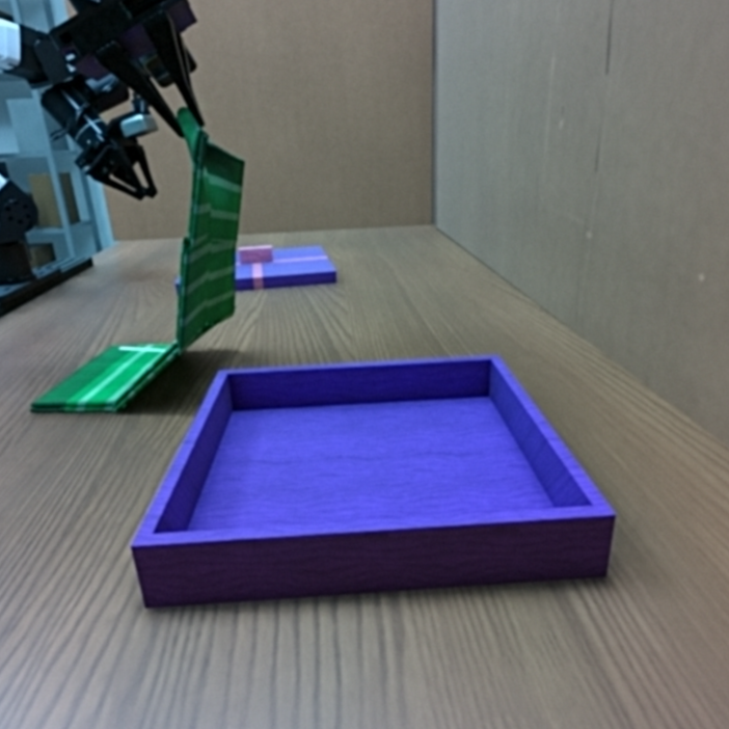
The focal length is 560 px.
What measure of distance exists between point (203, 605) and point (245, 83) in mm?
1275

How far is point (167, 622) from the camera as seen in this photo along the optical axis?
0.274m

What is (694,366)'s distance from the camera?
43.0cm

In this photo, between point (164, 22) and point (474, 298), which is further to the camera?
point (474, 298)

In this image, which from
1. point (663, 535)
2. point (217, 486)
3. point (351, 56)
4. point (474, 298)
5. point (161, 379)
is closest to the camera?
point (663, 535)

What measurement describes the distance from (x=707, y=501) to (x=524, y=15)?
655 mm

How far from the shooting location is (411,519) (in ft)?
0.908

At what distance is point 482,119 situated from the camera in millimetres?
936

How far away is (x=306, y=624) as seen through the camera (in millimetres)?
270

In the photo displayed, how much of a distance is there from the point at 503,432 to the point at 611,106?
0.337m

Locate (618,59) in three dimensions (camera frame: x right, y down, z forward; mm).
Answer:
(232, -278, 506)

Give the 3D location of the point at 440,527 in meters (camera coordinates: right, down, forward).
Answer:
(0.037, 0.079, 0.272)

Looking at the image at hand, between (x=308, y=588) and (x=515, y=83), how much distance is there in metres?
0.738

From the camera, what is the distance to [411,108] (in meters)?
1.333

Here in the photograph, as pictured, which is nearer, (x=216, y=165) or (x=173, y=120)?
(x=173, y=120)

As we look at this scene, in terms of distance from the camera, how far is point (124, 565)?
12.32 inches

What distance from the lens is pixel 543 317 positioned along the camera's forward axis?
69.3 centimetres

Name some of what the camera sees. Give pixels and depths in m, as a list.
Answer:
- box (261, 467): 0.391 m
- lid (287, 263): 0.959 m
